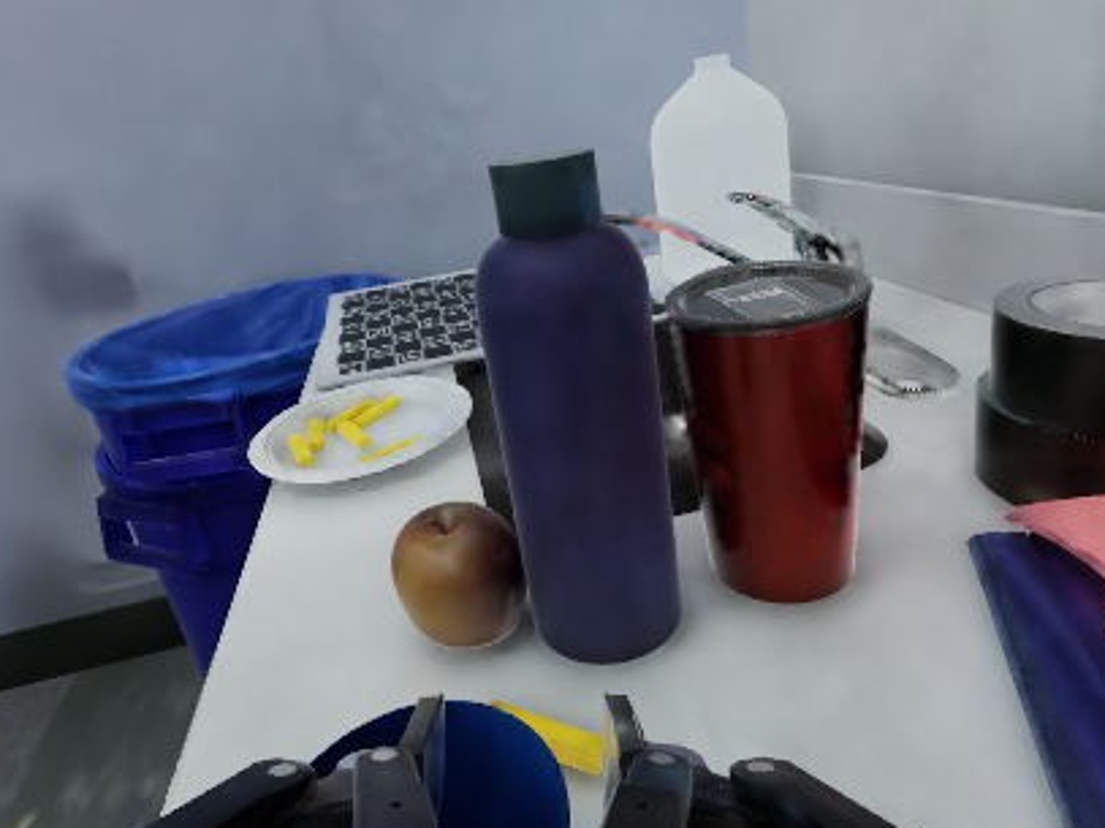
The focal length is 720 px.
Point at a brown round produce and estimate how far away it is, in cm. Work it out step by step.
Location: (449, 587)
Edges: (458, 502), (458, 648)
Apparent size = 648 − 502 = 146 px
Physical size ≈ 6.7 cm
Depth = focal length × physical size / apparent size = 720 × 6.7 / 146 = 33.0 cm
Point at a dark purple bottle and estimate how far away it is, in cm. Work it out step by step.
Location: (587, 479)
Edges: (544, 152), (608, 664)
Apparent size = √((608 − 544)² + (664 − 152)²) = 516 px
Physical size ≈ 22.2 cm
Depth = focal length × physical size / apparent size = 720 × 22.2 / 516 = 31.0 cm
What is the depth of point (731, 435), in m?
0.32
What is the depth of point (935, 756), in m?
0.26
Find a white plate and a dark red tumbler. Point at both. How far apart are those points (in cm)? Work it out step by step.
White plate: pixel (424, 400), depth ≈ 64.3 cm
Dark red tumbler: pixel (794, 386), depth ≈ 29.6 cm
Gap across the image ≈ 20.6 cm
Depth gap = 64.3 − 29.6 = 34.7 cm
Distance = √(gap across the image² + depth gap²) = √(20.6² + 34.7²) = 40.4 cm
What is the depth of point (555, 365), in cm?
27.8
